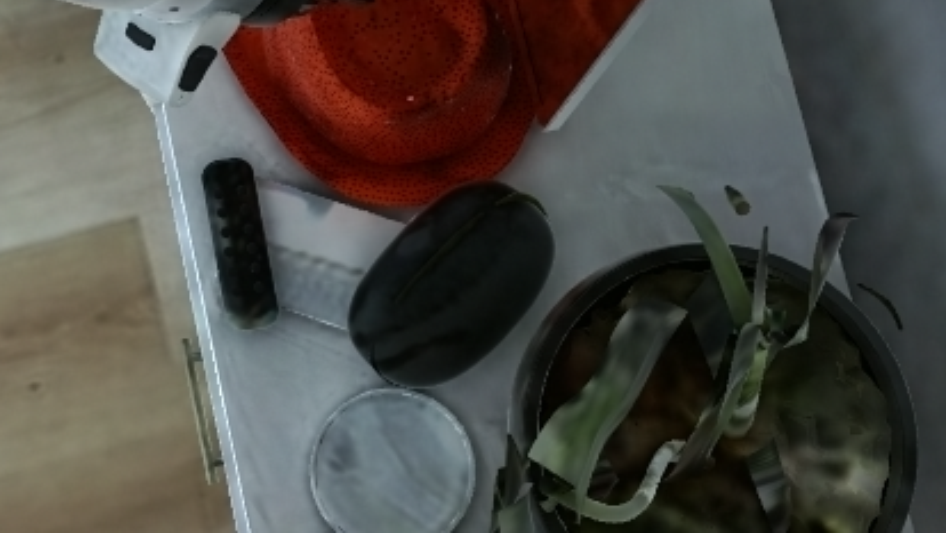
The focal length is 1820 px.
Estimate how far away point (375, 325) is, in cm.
122.5
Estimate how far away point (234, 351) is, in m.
1.29
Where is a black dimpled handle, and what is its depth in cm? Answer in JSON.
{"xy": [229, 191], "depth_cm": 128.9}
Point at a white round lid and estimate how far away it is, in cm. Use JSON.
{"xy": [369, 463], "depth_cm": 126.7}
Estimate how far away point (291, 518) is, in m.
1.27
